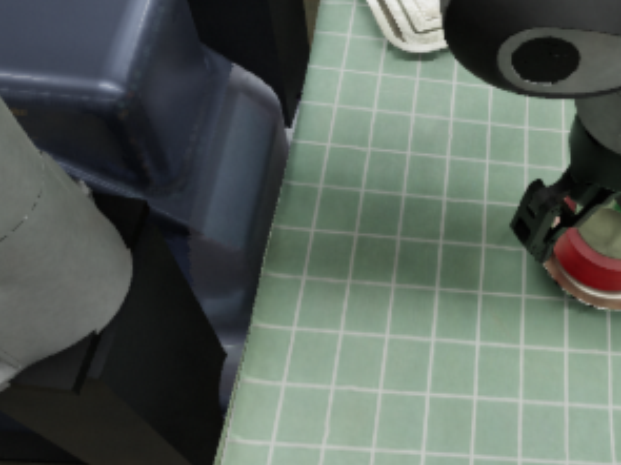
<question>The shallow silver dish seen at [579, 291] — depth?
A: 62 cm
B: 116 cm</question>
<answer>A</answer>
<question>Give me the depth of the spot at [17, 13].
A: 41 cm
B: 79 cm</question>
<answer>B</answer>
<question>how far away is the spot at [51, 43] from the camera in this shot
A: 114 cm
B: 170 cm
C: 52 cm
D: 77 cm</question>
<answer>D</answer>
<question>Is the spot at [203, 383] or the spot at [89, 108] the nearer one?
A: the spot at [89, 108]
B: the spot at [203, 383]</question>
<answer>A</answer>
<question>The spot at [51, 78] is how far from the camera?
A: 75 cm
B: 44 cm</question>
<answer>A</answer>
